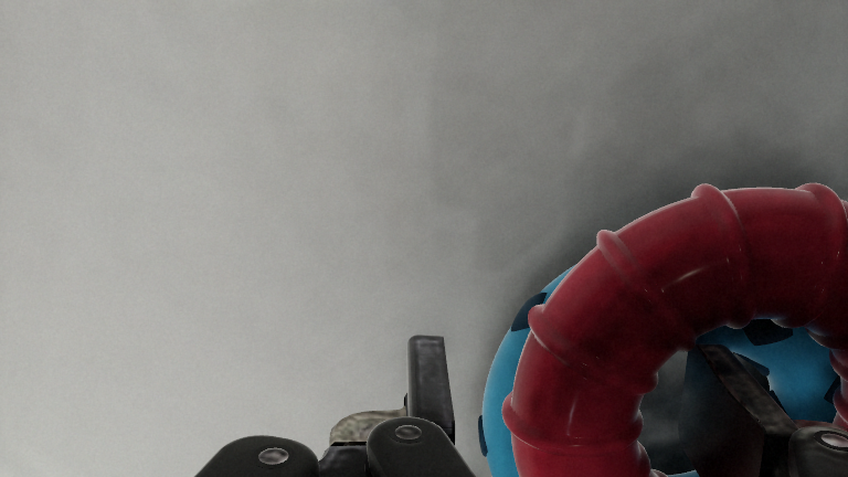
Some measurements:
pointing line of jaws within 1 inch of the surface at (x=283, y=195)
Format: JSON
=> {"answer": false}
What is the lateral distance, with direction, from the gripper tips to the surface at (x=817, y=351)? Measure in inches. No need to be exact. Format: JSON Use signs: + is left.
=> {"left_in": -2}
Work out how far the gripper fingertips are from the surface at (x=657, y=404). Measure in inches. No need to be exact. Format: JSON
=> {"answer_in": 3}
Would the surface at (x=283, y=195) remain out ahead of the end effector after it moves 0.8 inches forward? Format: JSON
=> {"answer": true}
